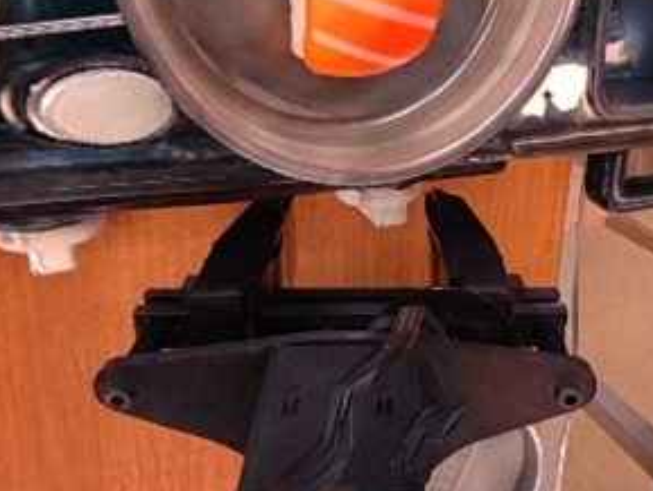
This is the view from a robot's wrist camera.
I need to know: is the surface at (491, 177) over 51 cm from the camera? no
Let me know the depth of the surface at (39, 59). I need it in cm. ~13.3 cm
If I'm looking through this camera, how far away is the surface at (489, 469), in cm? ~21.6 cm
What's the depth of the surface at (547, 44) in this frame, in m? ~0.126 m
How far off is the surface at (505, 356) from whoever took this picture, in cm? ~12.3 cm
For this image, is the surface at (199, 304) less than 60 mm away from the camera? no
